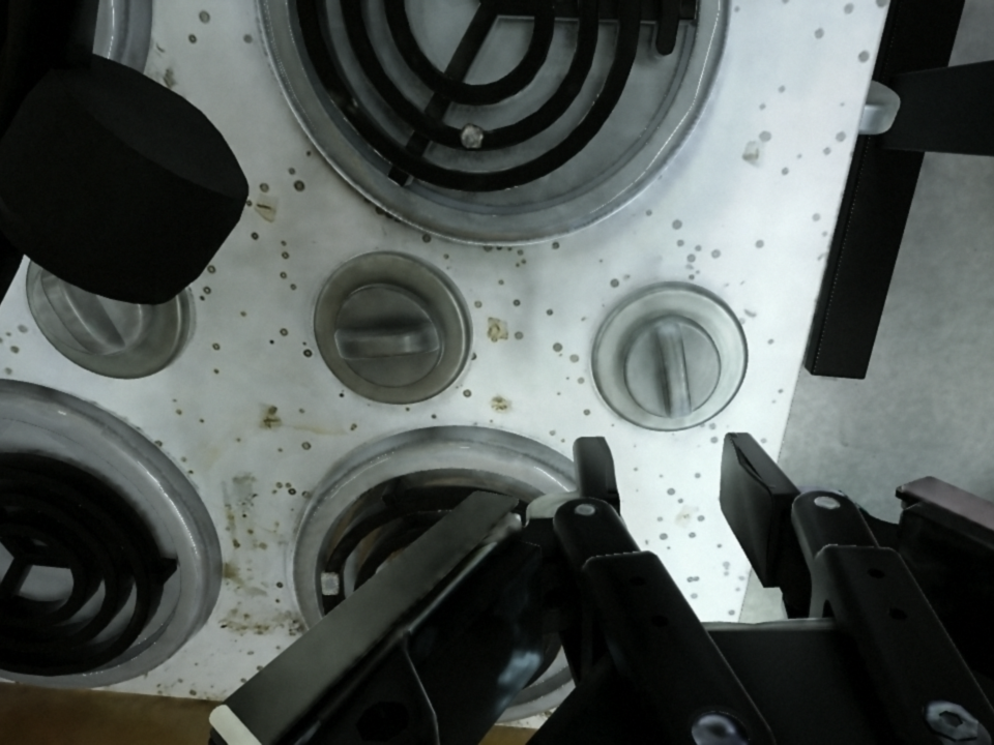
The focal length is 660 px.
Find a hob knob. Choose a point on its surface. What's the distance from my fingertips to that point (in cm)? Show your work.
Where the fingertips would meet: pixel (663, 463), depth ~ 17.1 cm
Hob knob: pixel (669, 366), depth ~ 20.8 cm
Forward = object depth - fingertip depth = 20.8 - 17.1 = 3.7 cm
Right of the fingertips ~ 0.8 cm
Down from the fingertips ~ -2.5 cm
Distance = sqrt(forward**2 + right**2 + down**2) = sqrt(3.7**2 + 0.8**2 + (-2.5)**2) = 4.5 cm
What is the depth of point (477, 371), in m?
0.232
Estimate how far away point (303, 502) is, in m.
0.251
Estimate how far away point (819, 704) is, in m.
0.081
